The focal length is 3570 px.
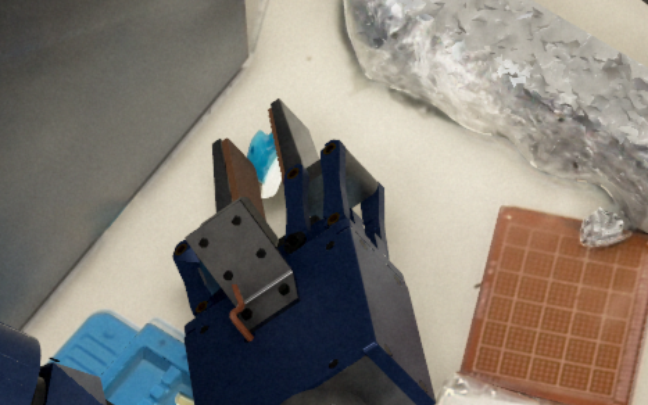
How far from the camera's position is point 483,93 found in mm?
1522

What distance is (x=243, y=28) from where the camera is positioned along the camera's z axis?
5.078 feet

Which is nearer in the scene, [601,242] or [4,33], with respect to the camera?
[4,33]

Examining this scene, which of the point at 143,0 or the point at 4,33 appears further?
the point at 143,0

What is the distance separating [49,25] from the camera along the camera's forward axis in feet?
4.52

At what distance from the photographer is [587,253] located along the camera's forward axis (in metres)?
1.51

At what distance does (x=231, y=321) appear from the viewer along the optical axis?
54.65 inches

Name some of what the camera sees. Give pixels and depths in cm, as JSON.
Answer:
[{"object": "crumpled foil ball", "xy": [612, 226], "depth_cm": 150.9}, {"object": "brown perfboard", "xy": [548, 286], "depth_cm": 150.6}]

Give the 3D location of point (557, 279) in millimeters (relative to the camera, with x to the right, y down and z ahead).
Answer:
(98, 33, 1508)

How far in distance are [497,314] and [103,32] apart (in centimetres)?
21.1

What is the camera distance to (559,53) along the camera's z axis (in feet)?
4.94

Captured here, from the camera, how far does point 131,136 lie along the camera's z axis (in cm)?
150.0

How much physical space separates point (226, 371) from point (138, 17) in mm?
164

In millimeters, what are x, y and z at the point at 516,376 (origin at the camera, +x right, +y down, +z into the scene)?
(80, 72, 1483)

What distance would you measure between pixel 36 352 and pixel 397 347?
0.23m

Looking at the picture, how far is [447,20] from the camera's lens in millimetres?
1535

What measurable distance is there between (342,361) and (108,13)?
18.8 cm
